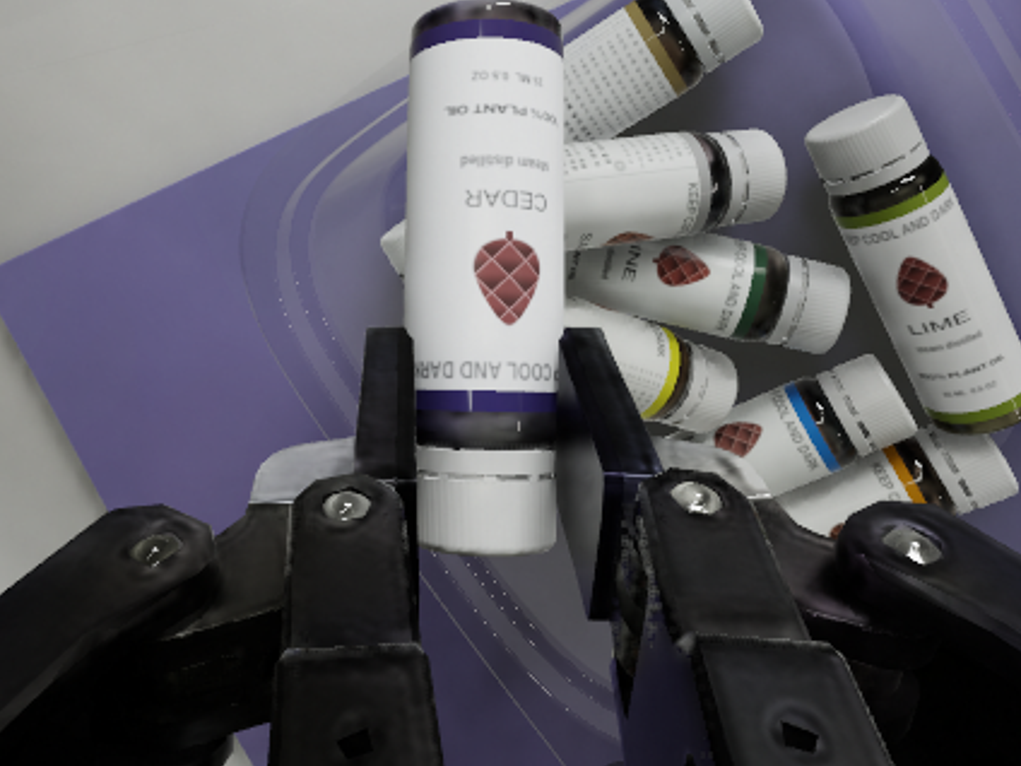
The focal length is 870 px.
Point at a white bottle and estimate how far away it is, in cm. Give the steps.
Location: (477, 78)
Edges: (404, 224), (562, 224)
Size in the image = 562 - 404 = 158 px
Physical size ≈ 2.3 cm
Distance = focal length · physical size / size in the image = 870 · 2.3 / 158 = 12.7 cm
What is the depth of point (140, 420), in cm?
28.1
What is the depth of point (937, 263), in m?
0.188
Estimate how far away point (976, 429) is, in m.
0.198
